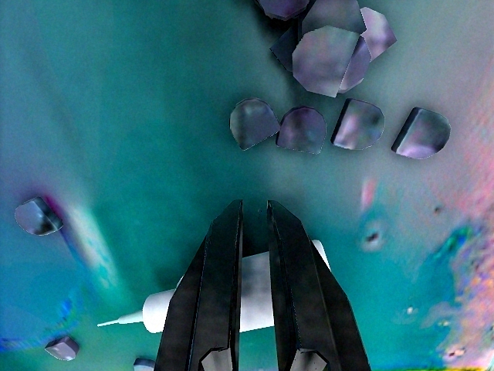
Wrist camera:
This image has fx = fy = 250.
The approach depth from the fingertips to pixel 111,222 is about 2 centimeters.
Depth-wise, along the approach, pixel 89,79 lies in front of the fingers by 3 centimeters.
Straight-line range from the fingertips to pixel 346,100: 5 centimeters.
Compared with the jaws, pixel 111,222 is off to the left.
Taken left-right from the claw, pixel 89,79 is located 7 centimeters left.
